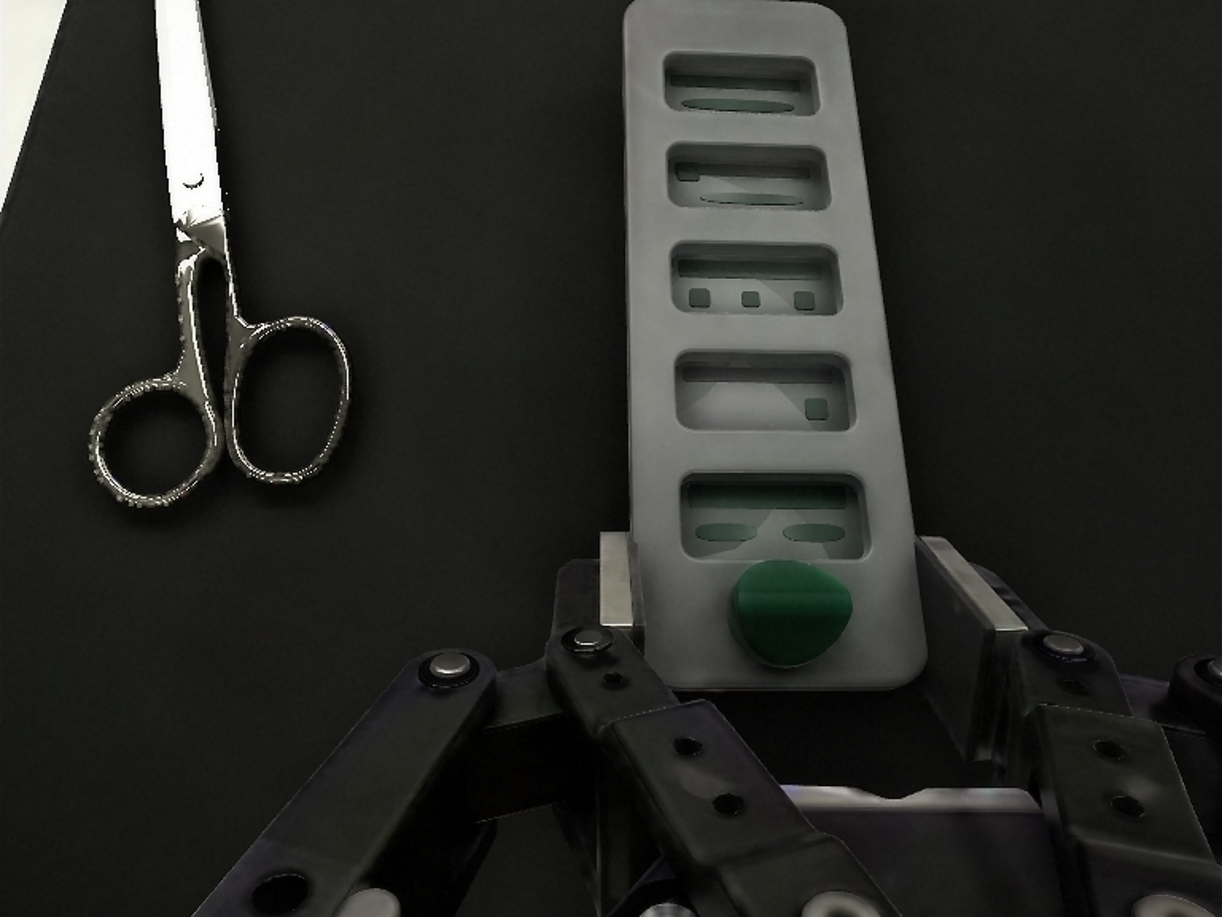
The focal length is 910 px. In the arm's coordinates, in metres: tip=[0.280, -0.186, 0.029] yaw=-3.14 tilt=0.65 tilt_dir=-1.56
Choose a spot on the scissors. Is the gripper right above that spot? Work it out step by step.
Scissors: pixel (202, 169)
Where the gripper would land: (756, 585)
Gap right in the image ≈ -0.121 m
Gap up in the image ≈ 0.091 m
Image right, in the arm's axes = (cos(yaw), sin(yaw)) = (cos(-3.14), sin(-3.14)) = (-1.000, -0.002)
Image up, in the arm's axes = (-sin(yaw), cos(yaw)) = (0.002, -1.000)
Move = gap right × image right + gap up × image up = -0.121 × (-1.000, -0.002) + 0.091 × (0.002, -1.000) = (0.121, -0.091) m
Target = tip + move = (0.280, -0.186) + (0.121, -0.091) = (0.401, -0.277) m
Length of the move = √(0.121² + (-0.091)²) = 0.151 m
Lined up (within 0.02 m)? 0.151 ≥ 0.02, so no
